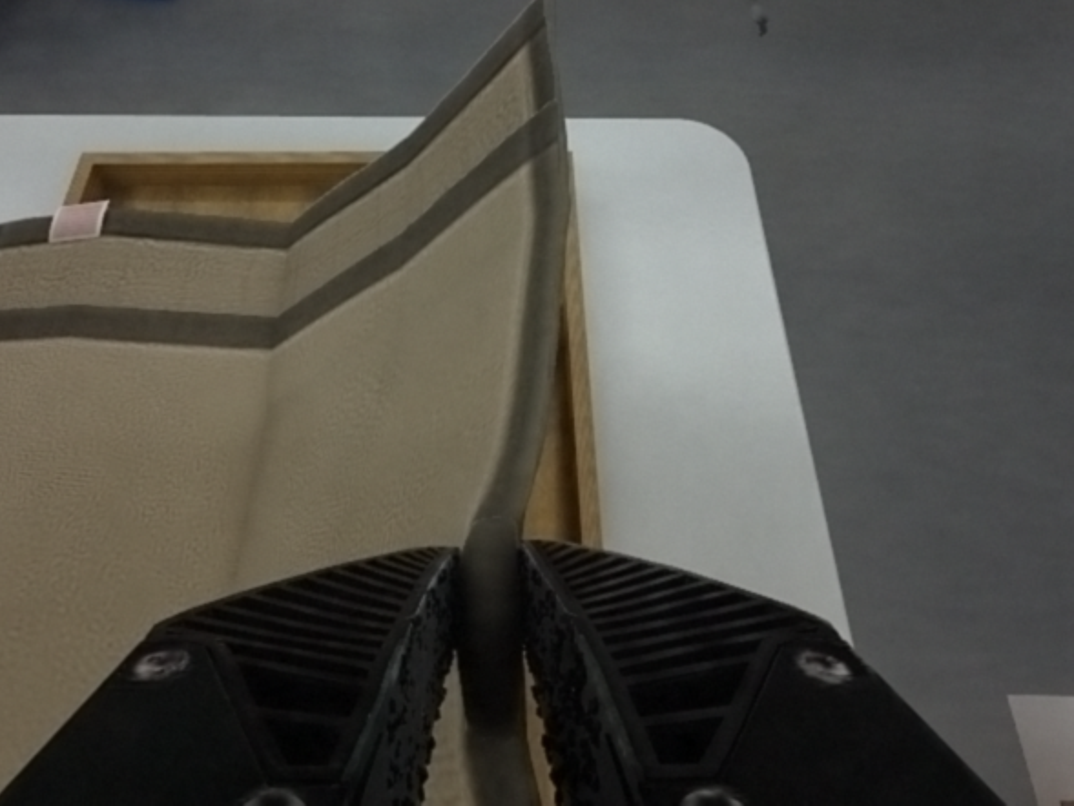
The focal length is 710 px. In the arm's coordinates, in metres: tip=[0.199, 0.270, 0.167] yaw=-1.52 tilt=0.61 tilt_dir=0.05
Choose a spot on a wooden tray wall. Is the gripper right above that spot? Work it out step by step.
Wooden tray wall: at (334, 165)
Where the gripper would land: (491, 674)
Offset right in the image ≈ -0.083 m
Offset up in the image ≈ 0.247 m
Image right, in the arm's axes = (cos(yaw), sin(yaw)) = (cos(-1.52), sin(-1.52)) = (0.051, -0.999)
Image up, in the arm's axes = (-sin(yaw), cos(yaw)) = (0.999, 0.051)
Move = offset right × image right + offset up × image up = -0.083 × (0.051, -0.999) + 0.247 × (0.999, 0.051) = (0.243, 0.096) m
New position = tip + move = (0.199, 0.270) + (0.243, 0.096) = (0.442, 0.366) m
Length of the move = √(0.243² + 0.096²) = 0.261 m
Lined up (within 0.02 m)? 0.261 ≥ 0.02, so no
